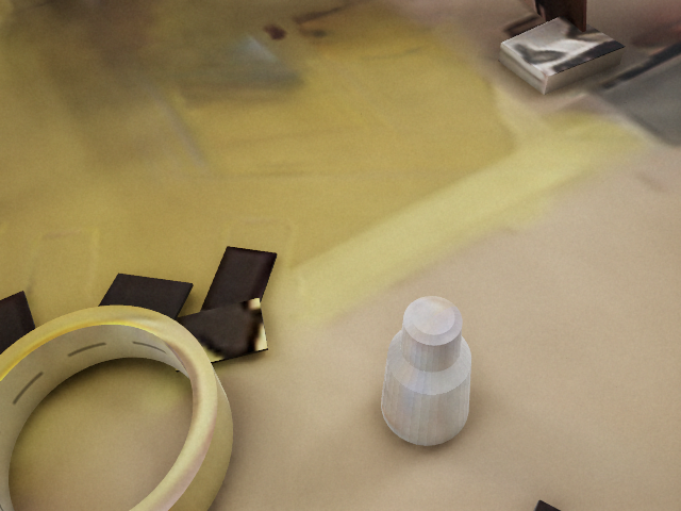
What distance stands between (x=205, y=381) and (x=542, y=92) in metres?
0.237

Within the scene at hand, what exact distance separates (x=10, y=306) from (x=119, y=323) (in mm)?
72

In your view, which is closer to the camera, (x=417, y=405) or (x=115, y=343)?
(x=417, y=405)

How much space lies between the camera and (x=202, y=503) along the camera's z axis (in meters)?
0.220

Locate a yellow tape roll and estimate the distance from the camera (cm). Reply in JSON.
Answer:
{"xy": [212, 417], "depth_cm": 21.9}

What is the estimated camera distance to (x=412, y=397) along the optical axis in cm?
21.5

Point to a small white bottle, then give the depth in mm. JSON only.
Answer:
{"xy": [443, 400], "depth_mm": 214}

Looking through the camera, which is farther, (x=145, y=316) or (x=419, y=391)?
(x=145, y=316)

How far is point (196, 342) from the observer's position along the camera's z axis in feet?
0.776

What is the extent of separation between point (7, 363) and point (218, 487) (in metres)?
0.087

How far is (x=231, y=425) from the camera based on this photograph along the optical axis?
9.48 inches

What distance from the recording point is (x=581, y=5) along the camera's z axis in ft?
1.179

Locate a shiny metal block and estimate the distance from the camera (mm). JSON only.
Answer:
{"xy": [545, 62], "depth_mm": 352}

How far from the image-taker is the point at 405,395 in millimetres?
216

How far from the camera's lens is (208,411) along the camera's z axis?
220 millimetres

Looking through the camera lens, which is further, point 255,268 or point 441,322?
point 255,268

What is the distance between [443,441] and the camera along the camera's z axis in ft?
0.772

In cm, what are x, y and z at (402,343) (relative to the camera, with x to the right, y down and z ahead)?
(1.9, 2.7, 20.8)

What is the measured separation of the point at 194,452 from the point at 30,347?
77 mm

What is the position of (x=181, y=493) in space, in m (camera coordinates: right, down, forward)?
(-0.049, 0.073, 0.205)
